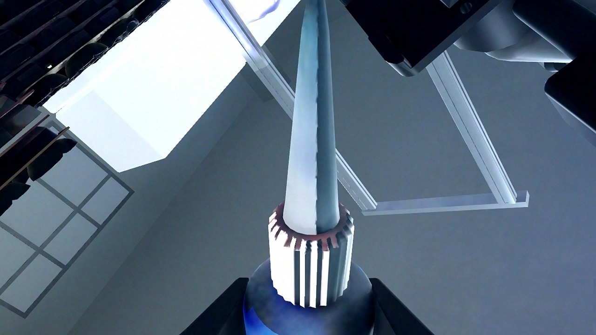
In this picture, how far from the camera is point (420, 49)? approx. 14.5 cm
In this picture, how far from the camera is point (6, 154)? approx. 70.0 cm
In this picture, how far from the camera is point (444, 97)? approx. 88.3 cm
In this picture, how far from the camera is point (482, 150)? approx. 94.5 cm
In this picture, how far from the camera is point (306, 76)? approx. 6.4 cm
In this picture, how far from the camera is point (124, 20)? approx. 86.4 cm
